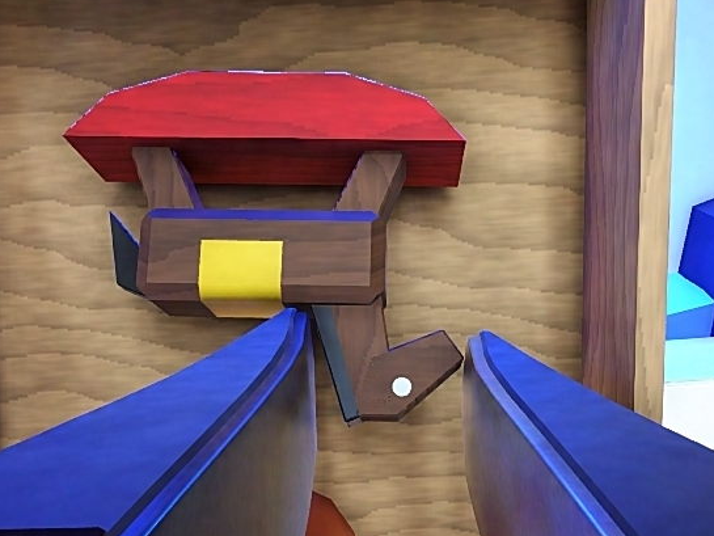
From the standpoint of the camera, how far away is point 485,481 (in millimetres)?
111

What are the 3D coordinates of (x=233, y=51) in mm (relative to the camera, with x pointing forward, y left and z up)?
(150, 19, 34)

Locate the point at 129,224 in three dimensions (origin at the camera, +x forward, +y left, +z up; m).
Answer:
(0.157, 0.037, 0.007)

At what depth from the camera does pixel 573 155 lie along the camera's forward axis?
15.1cm

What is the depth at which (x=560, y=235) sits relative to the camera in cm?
15.4

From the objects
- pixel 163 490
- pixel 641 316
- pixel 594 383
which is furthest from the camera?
pixel 594 383

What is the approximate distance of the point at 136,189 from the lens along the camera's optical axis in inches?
6.13

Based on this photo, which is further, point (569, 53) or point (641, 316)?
point (569, 53)

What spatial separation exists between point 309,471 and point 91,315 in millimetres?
60

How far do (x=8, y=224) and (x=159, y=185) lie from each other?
0.038 metres

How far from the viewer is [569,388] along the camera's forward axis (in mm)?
104

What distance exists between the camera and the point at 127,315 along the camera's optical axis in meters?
0.160

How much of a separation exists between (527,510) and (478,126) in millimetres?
75

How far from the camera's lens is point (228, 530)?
0.271 feet

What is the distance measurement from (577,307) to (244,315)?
0.056m

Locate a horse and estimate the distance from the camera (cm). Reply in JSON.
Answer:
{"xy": [220, 136], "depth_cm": 13.1}

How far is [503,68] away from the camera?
0.489 ft

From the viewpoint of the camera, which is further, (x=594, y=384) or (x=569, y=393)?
(x=594, y=384)
